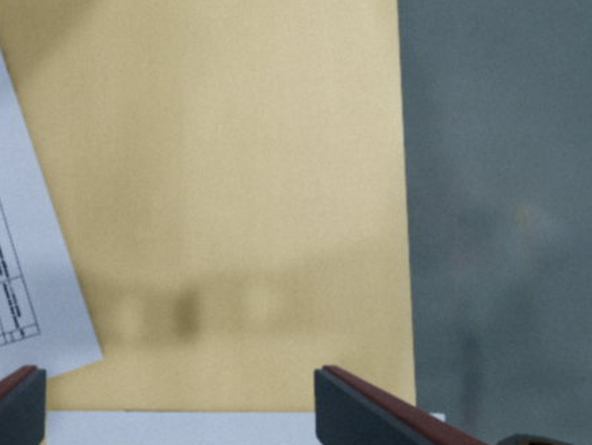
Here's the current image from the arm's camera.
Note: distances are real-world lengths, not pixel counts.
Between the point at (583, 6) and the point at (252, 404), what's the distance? The 3D distance between the point at (583, 6) and the point at (252, 404) comes to 71.3 cm.
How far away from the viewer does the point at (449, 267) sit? In camera coordinates, the point at (449, 267) has a depth of 63.0 cm.
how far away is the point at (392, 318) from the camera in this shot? Measured from the camera, the point at (392, 318) is 27.1 cm away.
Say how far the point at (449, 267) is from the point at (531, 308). From the point at (449, 267) to the point at (531, 308) it is 11.3 cm.
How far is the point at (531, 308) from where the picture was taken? Measured from the camera, the point at (531, 308) is 66.2 cm away.
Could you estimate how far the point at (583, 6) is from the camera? In camera coordinates, the point at (583, 6) has a depth of 71.2 cm.
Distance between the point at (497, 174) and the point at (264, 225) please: Measured in 3D, the distance from the point at (497, 174) to the point at (264, 225) is 48.5 cm.
